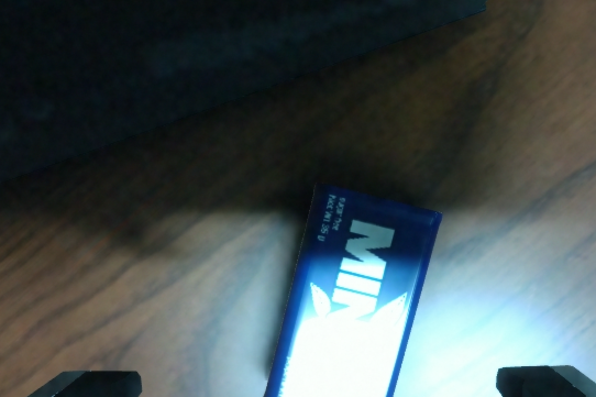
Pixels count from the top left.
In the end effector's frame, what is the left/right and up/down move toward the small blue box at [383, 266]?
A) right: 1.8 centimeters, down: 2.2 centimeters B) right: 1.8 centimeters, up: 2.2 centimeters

B

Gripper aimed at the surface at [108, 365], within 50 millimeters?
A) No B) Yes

A

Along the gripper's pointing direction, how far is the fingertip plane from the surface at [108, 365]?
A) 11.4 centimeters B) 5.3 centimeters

B

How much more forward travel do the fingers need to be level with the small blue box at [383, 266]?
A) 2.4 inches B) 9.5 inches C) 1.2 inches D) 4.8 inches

C

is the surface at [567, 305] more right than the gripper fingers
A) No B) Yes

B

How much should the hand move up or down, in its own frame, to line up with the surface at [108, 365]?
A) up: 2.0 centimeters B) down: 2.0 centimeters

B

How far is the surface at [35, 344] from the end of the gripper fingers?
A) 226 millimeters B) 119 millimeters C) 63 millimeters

B

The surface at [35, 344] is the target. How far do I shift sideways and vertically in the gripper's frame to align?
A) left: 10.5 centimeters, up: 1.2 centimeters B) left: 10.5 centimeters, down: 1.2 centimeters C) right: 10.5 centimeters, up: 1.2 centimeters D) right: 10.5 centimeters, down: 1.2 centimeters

B

